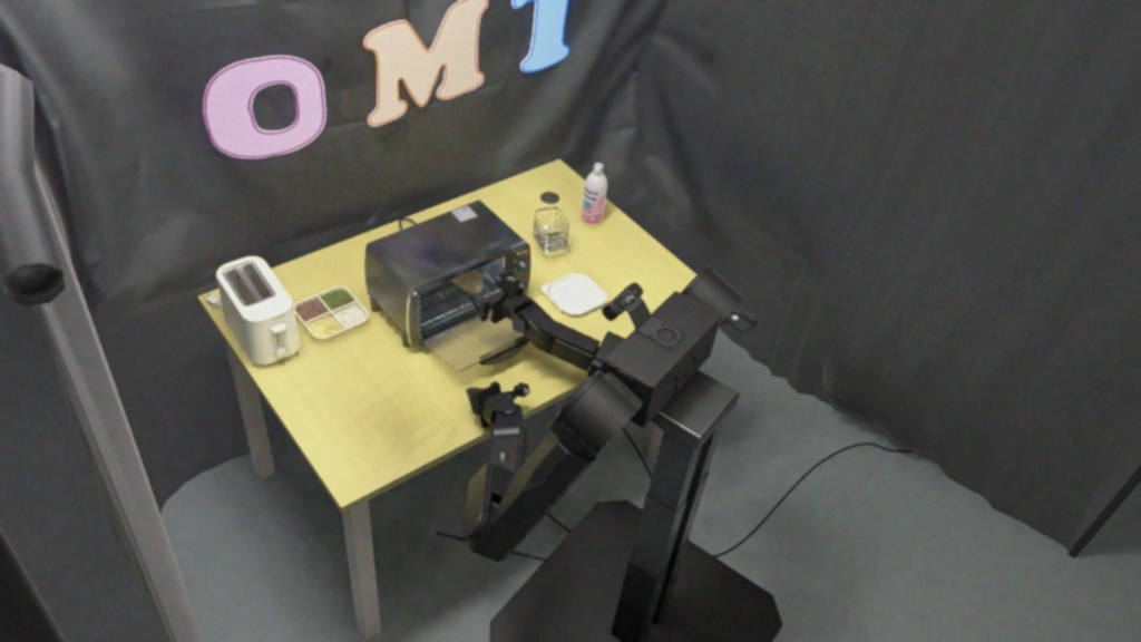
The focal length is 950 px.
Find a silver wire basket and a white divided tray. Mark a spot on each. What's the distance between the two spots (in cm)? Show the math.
Silver wire basket: pixel (551, 246), depth: about 271.5 cm
White divided tray: pixel (320, 339), depth: about 241.2 cm
Offset across the image: about 63.4 cm
Depth offset = 271.5 - 241.2 = 30.3 cm
Total distance = sqrt(offset across the image^2 + depth offset^2) = sqrt(63.4^2 + 30.3^2) = 70.3 cm
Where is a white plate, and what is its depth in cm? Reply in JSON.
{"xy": [574, 285], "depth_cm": 266.1}
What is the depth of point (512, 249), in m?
2.44
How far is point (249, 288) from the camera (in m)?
2.31
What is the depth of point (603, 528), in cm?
268.2
